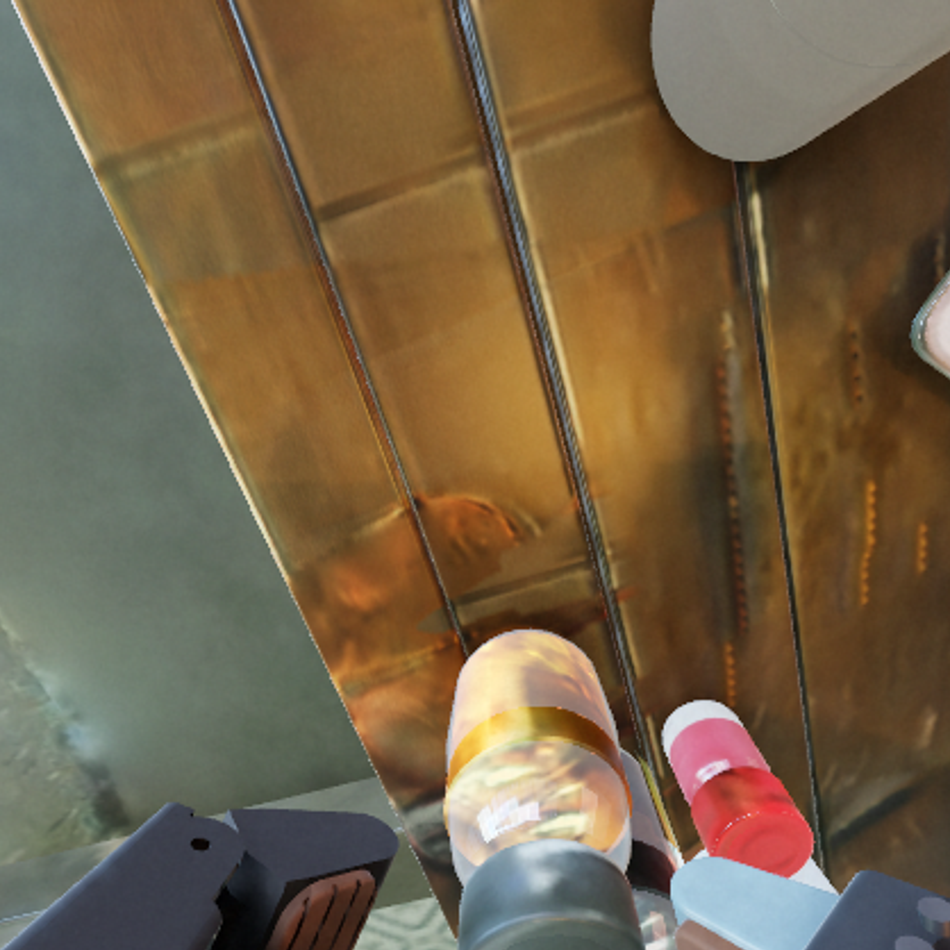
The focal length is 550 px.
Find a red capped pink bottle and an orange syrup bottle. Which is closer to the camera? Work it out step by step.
Red capped pink bottle: pixel (694, 739), depth ≈ 16.0 cm
Orange syrup bottle: pixel (535, 692), depth ≈ 13.1 cm
Compare the depths: 13.1 < 16.0
Answer: orange syrup bottle
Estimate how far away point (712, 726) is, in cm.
16.2
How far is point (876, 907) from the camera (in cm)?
6.9
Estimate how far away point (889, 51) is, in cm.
7.8
